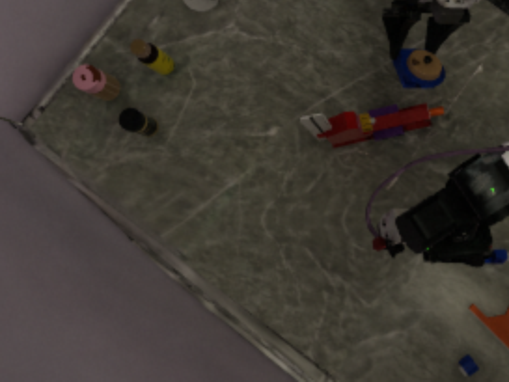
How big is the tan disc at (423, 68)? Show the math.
Actual size ≈ 8.0 cm
Endpoints: (395, 68), (443, 68)
Size in the image = 443 - 395 = 48 px
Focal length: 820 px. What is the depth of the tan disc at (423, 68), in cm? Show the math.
Distance from the camera = focal length · actual size / size in the image = 820 · 8.0 / 48 = 136.7 cm
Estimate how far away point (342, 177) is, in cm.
148.2
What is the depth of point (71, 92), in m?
1.537
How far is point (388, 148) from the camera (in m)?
1.486
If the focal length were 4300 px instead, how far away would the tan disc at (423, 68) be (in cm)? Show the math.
Distance from the camera = focal length · actual size / size in the image = 4300 · 8.0 / 48 = 716.7 cm
